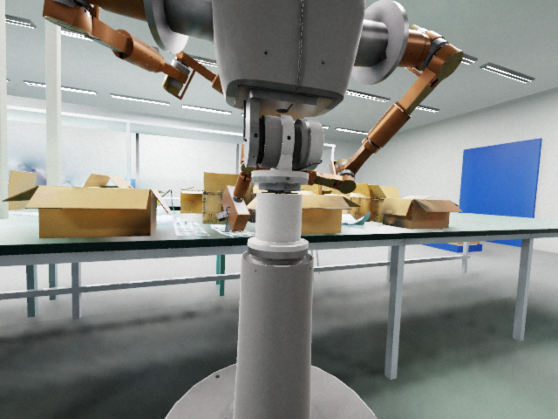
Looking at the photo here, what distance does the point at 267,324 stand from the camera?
475mm

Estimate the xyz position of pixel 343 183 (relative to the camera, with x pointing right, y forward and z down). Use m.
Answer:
(0.216, 0.814, -0.086)

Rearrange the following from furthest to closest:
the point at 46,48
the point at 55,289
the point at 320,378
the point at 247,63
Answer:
the point at 55,289
the point at 46,48
the point at 320,378
the point at 247,63

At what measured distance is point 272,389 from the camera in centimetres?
47.9

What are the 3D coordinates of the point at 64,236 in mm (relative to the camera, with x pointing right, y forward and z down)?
(-647, 739, 80)

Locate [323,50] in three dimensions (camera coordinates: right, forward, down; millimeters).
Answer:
(82, 454, -295)

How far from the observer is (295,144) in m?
0.497

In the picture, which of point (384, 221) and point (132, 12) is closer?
point (132, 12)

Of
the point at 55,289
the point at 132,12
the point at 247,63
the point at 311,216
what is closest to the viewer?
the point at 247,63

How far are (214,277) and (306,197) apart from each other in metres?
1.340

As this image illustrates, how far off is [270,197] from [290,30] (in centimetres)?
30.3

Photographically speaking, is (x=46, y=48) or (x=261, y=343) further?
(x=46, y=48)

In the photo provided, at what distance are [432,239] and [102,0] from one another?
4.796 feet

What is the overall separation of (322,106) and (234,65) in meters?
0.203

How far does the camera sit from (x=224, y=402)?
2.133ft

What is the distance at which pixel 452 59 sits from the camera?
0.618 m

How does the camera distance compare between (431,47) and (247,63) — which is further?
(431,47)

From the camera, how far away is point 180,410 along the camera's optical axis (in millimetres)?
623

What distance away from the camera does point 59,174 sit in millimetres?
1166

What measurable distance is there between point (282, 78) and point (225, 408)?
789 mm

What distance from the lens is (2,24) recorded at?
107.3 cm

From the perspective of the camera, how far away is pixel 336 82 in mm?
469

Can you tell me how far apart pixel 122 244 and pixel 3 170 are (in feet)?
2.933
